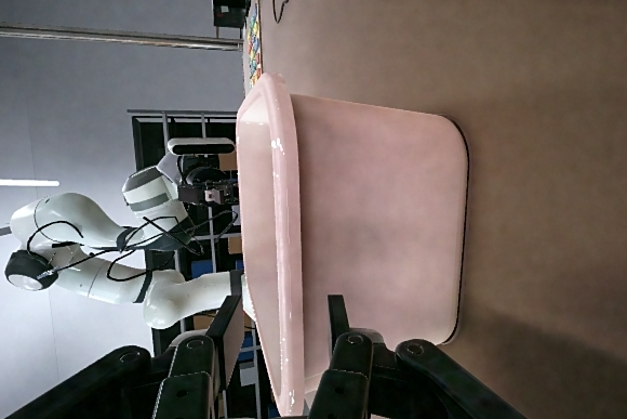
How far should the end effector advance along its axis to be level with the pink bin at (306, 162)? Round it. Estimated 4 cm.
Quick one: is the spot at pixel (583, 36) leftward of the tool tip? No.
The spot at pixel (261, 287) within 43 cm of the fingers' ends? Yes.
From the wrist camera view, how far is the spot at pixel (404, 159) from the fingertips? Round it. roughly 12 cm
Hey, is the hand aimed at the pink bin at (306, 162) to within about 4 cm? No.
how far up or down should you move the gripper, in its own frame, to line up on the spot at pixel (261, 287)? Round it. Move the gripper 10 cm down.
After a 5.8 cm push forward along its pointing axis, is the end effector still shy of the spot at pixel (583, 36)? No.
